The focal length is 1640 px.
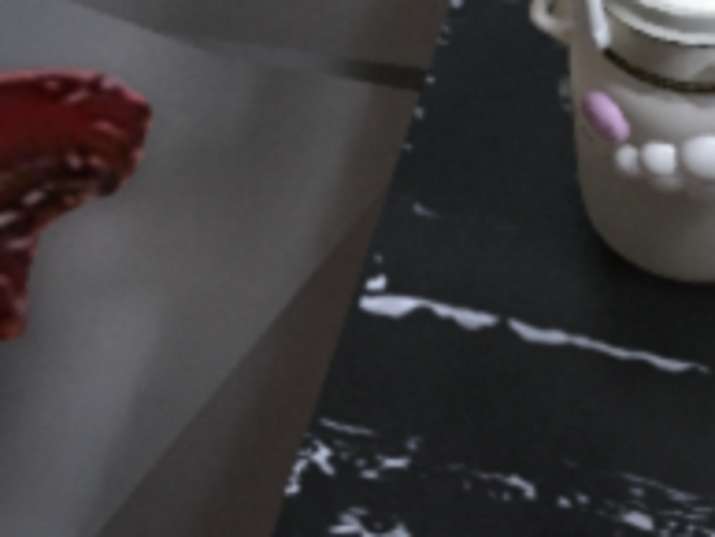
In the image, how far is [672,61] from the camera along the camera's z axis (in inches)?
19.50

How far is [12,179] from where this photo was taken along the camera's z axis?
944 mm

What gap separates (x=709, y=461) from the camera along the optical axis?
0.569 metres

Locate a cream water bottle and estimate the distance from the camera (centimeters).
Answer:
[657, 149], 52.6 centimeters

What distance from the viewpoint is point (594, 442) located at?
58.0 cm

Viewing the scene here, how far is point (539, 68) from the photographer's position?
0.666 metres

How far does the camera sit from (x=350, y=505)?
58.4 centimetres
